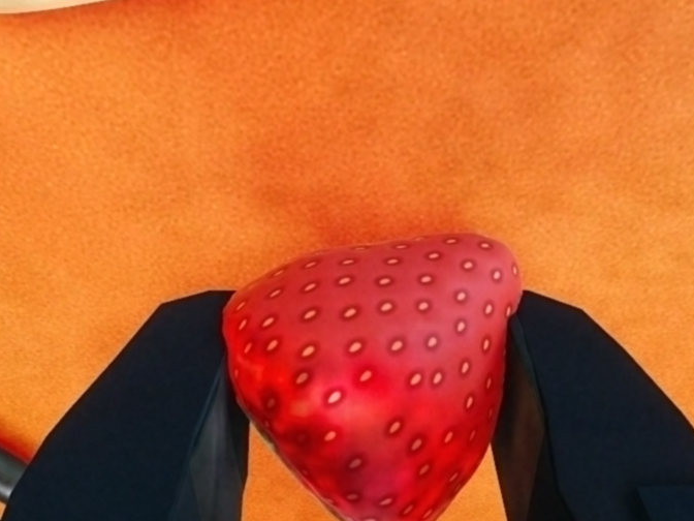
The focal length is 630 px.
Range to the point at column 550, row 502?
0.062 meters.
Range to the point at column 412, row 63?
0.101 meters.
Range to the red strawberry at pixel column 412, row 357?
0.072 meters.
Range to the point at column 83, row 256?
0.122 meters.
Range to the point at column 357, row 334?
0.072 meters.
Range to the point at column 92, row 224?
0.118 meters.
